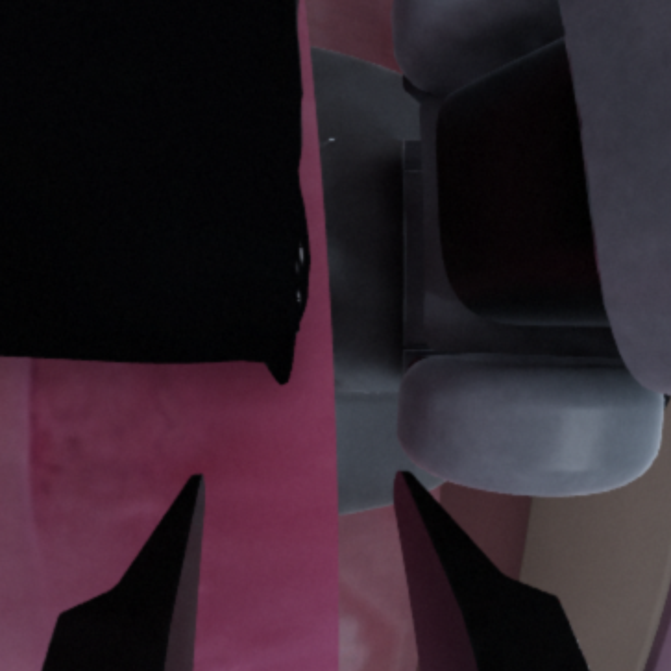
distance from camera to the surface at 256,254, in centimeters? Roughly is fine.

Around 17 centimeters

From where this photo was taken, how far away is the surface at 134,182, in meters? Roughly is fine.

Around 0.15 meters

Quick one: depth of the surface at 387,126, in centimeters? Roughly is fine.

Around 56 centimeters

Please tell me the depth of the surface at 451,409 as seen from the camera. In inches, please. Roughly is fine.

Around 8 inches

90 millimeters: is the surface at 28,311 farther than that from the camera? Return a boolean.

True

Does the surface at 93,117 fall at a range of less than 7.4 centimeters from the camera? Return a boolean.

False

